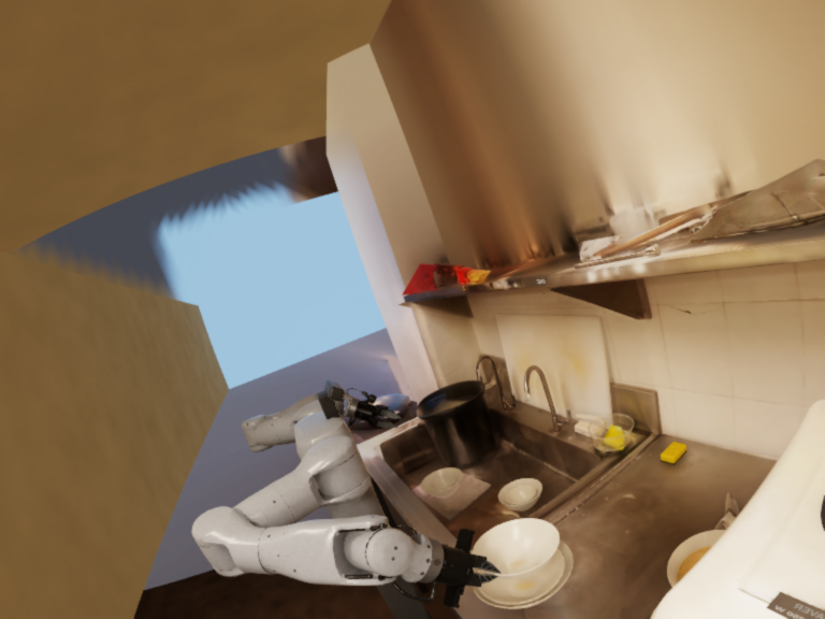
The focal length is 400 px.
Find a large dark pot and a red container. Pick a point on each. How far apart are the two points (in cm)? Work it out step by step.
Large dark pot: pixel (472, 422), depth ≈ 153.2 cm
Red container: pixel (423, 273), depth ≈ 154.8 cm
Difference across the image ≈ 61.9 cm
Depth difference = 154.8 - 153.2 = 1.6 cm
Total distance = sqrt(difference across the image^2 + depth difference^2) = sqrt(61.9^2 + 1.6^2) = 61.9 cm
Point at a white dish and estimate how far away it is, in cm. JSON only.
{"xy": [522, 507], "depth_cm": 111.6}
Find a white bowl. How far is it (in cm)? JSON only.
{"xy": [541, 540], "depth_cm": 69.5}
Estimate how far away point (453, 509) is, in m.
1.291
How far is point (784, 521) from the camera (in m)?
0.178
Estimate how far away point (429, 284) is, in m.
1.543
